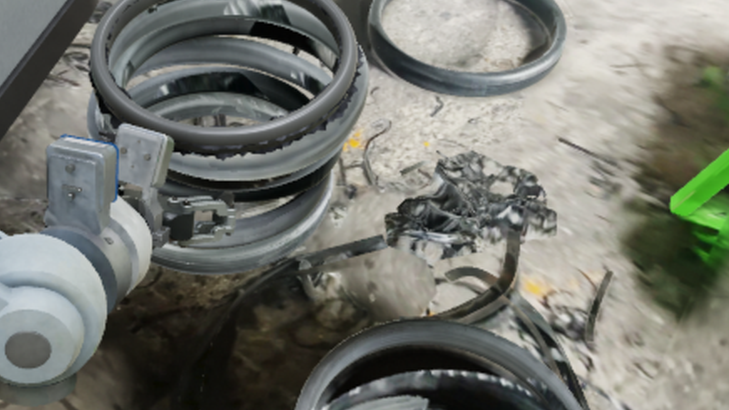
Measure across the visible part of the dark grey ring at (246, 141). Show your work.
Real size ≈ 24.4 cm
Edge pixels: (88, 72), (359, 72)
Apparent size = 359 − 88 = 271 px
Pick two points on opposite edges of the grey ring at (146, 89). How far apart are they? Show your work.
Real size ≈ 19.0 cm
Edge pixels: (133, 86), (300, 90)
Apparent size = √((300 − 133)² + (90 − 86)²) = 167 px
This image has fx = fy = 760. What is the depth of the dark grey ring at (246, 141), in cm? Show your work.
Depth = focal length × real size ÷ apparent size = 760 × 24.4 ÷ 271 = 68.4 cm
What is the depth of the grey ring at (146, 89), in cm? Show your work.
Depth = focal length × real size ÷ apparent size = 760 × 19.0 ÷ 167 = 86.5 cm
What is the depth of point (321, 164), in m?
0.737
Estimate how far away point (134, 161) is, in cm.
59.7
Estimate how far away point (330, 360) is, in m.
0.689
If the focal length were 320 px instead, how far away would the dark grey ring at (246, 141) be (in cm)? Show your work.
Depth = focal length × real size ÷ apparent size = 320 × 24.4 ÷ 271 = 28.8 cm
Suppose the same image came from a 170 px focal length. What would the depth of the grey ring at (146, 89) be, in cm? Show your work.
Depth = focal length × real size ÷ apparent size = 170 × 19.0 ÷ 167 = 19.3 cm
